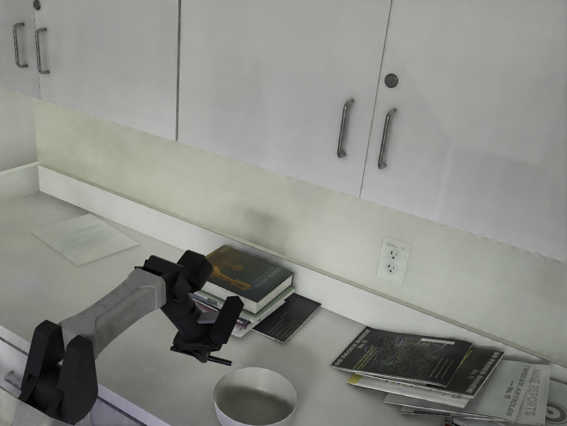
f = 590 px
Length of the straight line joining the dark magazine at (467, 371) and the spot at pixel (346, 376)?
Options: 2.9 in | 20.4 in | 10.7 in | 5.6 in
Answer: 10.7 in
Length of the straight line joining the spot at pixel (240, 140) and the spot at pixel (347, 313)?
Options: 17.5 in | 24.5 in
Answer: 24.5 in
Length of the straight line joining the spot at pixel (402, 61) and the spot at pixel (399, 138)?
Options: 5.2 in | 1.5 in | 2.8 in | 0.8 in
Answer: 5.2 in
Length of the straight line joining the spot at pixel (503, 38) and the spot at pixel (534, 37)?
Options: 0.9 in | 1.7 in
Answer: 1.7 in
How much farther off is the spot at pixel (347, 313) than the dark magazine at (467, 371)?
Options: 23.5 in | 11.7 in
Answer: 11.7 in
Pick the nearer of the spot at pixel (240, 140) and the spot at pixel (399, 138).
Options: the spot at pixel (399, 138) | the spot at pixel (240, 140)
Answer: the spot at pixel (399, 138)
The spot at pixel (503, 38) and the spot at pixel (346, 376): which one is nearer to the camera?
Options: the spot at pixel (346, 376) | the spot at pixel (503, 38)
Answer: the spot at pixel (503, 38)
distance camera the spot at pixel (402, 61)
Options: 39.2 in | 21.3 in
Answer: 39.2 in
